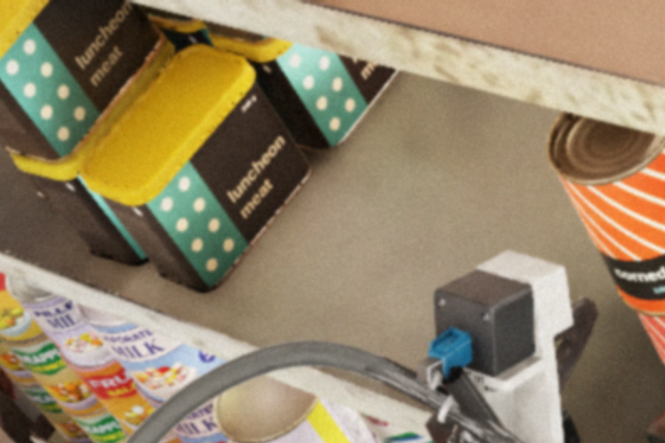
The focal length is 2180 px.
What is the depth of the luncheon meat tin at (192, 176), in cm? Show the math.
Real size ~ 10.1 cm
Edges: (136, 240), (264, 96)
Size in pixels = sqrt((264 - 136)**2 + (240 - 96)**2) = 193 px
Distance from the camera = focal length * real size / size in pixels = 2180 * 10.1 / 193 = 114.1 cm
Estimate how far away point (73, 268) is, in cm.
121.3
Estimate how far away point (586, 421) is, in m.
1.016
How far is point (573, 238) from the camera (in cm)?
108.9
